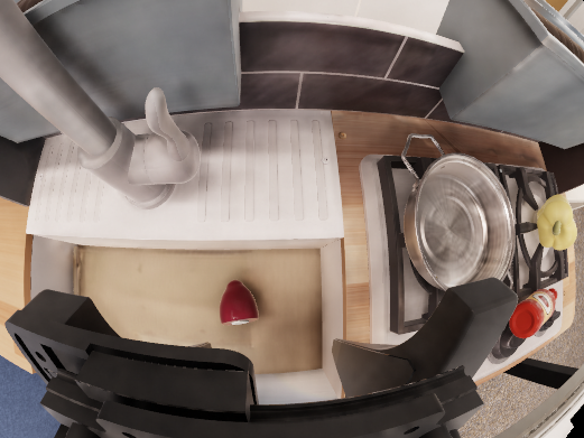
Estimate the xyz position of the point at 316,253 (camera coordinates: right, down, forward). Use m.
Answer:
(0.028, 0.040, 0.292)

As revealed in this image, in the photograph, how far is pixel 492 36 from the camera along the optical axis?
0.095 meters

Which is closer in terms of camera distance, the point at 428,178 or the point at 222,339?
the point at 428,178

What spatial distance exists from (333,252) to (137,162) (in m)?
0.176

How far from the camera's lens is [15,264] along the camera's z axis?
0.517ft

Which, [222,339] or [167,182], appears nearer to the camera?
[167,182]

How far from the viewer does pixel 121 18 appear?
63 mm

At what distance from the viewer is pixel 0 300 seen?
0.476ft

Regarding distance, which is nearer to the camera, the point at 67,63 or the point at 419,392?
the point at 419,392

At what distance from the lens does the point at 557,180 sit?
0.214m

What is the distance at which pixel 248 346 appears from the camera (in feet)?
0.846

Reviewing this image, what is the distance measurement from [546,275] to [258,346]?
330 millimetres

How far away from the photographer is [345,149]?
20.7 cm

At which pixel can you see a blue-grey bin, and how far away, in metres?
(484, 87), 0.120 metres

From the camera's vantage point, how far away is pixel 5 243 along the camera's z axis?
15.9 cm

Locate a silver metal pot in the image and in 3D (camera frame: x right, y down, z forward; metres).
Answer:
(478, 214), at (0.151, -0.002, 0.170)

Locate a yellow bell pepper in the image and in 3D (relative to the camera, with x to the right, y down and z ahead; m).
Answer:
[553, 216], at (0.243, 0.002, 0.149)

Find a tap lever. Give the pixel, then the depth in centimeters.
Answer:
(169, 155), 13.3 centimeters

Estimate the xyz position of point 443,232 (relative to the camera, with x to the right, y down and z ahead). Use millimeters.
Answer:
(109, 11, 163)

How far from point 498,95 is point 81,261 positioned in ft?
1.529

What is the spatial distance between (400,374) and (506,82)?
0.170m

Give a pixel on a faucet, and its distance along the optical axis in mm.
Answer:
(96,130), 101 mm
